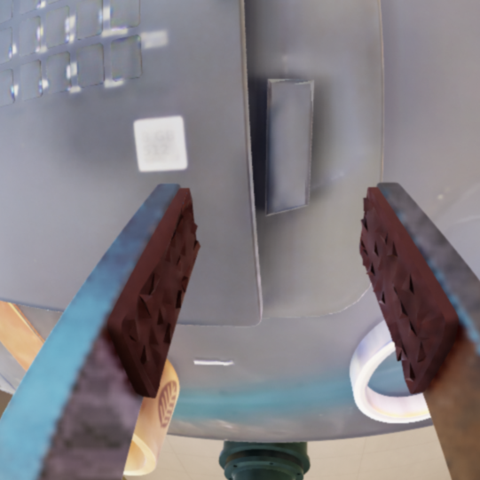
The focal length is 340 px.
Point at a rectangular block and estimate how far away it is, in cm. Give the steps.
Location: (286, 193)
Endpoints: (287, 211), (290, 79)
Apparent span = √((290 − 287)² + (211 − 79)²) = 132 px
True span ≈ 4.9 cm
Distance = focal length × true span ÷ apparent span = 340 × 4.9 ÷ 132 = 12.6 cm
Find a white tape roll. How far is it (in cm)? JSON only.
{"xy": [372, 354], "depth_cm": 16.1}
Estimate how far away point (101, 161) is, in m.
0.115
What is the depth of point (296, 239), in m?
0.140
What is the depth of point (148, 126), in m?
0.112
